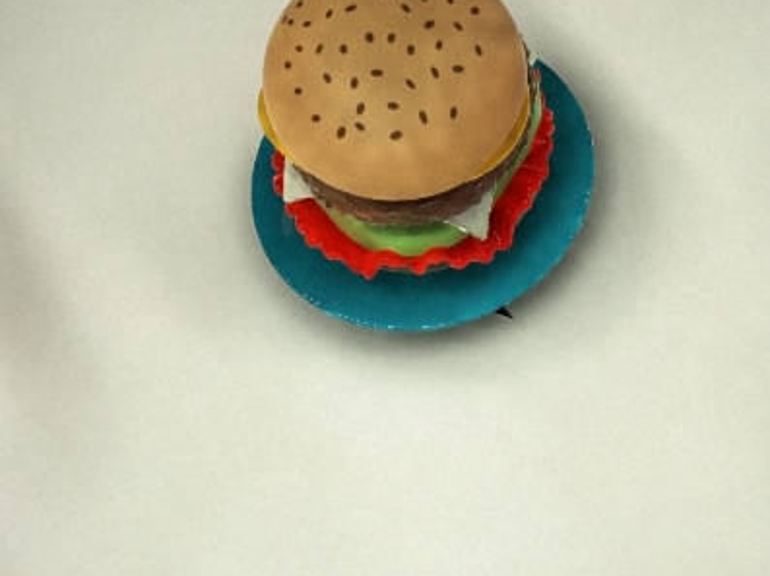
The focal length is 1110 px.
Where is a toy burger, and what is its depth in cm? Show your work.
Position in the image: (425, 103)
Edges: (271, 143), (539, 84)
Apparent size = sqrt((539 - 271)**2 + (143 - 84)**2) = 274 px
Physical size ~ 6.9 cm
Distance = focal length * physical size / apparent size = 1110 * 6.9 / 274 = 28.0 cm
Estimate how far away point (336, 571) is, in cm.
29.1
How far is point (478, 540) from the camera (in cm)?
29.0
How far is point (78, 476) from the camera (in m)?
0.309
